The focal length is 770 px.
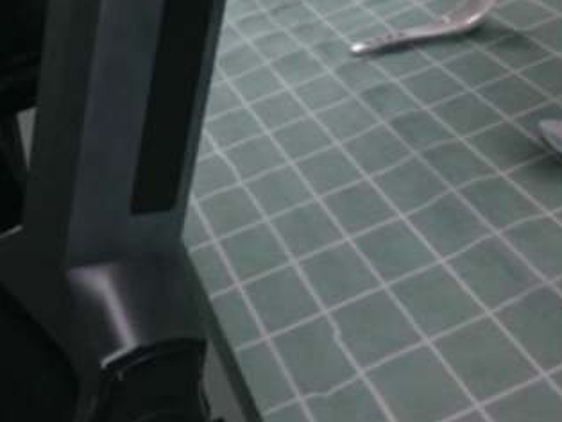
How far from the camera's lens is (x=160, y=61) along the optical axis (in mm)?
232

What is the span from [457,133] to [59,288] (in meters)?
0.388

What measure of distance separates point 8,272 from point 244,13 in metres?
0.547

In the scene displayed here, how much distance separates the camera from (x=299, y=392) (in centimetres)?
42.9

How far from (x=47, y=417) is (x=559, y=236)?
33.7cm

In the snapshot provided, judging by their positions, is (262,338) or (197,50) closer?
(197,50)

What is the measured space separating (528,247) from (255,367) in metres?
0.177

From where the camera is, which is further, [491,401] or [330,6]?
[330,6]

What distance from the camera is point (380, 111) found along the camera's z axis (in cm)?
60.1

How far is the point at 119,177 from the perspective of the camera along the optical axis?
0.239 metres

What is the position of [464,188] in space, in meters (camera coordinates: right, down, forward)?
(0.119, -0.015, 0.519)

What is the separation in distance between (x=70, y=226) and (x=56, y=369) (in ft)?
0.174

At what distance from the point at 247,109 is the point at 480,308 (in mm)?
273

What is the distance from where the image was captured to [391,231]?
508 mm

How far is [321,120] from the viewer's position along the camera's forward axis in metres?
0.611

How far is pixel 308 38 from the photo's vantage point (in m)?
0.708

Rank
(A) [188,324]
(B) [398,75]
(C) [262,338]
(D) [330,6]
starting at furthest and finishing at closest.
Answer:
(D) [330,6] → (B) [398,75] → (C) [262,338] → (A) [188,324]

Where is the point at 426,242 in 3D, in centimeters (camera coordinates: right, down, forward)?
(9.1, 1.9, 49.6)

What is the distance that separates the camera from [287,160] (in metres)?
0.582

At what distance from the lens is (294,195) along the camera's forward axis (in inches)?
21.66

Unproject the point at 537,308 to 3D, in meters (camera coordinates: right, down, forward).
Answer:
(0.140, 0.053, 0.443)

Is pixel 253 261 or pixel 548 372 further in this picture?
pixel 253 261

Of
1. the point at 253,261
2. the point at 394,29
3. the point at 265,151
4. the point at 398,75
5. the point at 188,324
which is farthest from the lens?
the point at 394,29
